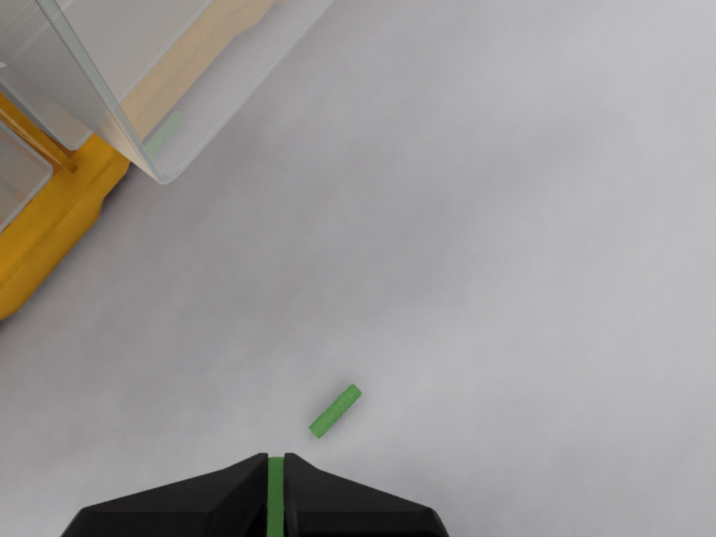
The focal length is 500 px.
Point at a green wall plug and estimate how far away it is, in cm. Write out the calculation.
Position in the image: (348, 398)
Endpoints: (313, 433), (358, 388)
Span in the image = √((358 − 313)² + (433 − 388)²) = 64 px
Physical span ≈ 2.4 cm
Distance from the camera = focal length × physical span ÷ span in the image = 500 × 2.4 ÷ 64 = 18.8 cm
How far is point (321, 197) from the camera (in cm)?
22.2
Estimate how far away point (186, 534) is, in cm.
6.0
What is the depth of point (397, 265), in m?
0.21
